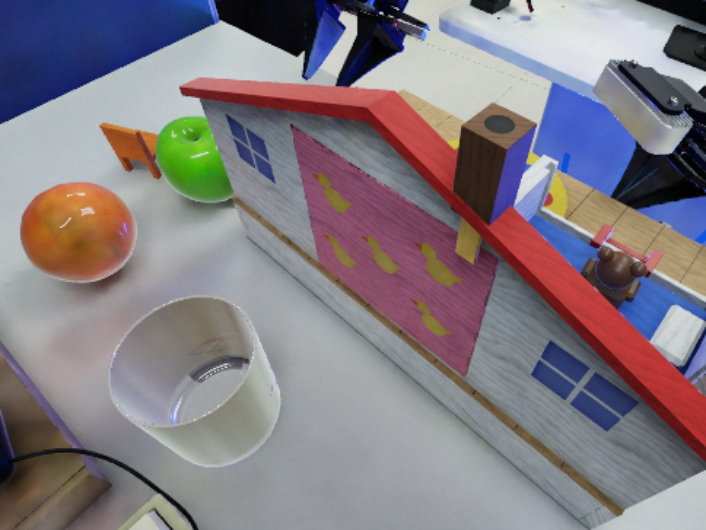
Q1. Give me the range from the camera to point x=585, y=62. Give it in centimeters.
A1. 57.9 centimetres.

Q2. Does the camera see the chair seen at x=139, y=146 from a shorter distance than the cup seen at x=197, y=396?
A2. No.

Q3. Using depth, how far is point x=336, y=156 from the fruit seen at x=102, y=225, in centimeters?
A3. 22.9 centimetres.

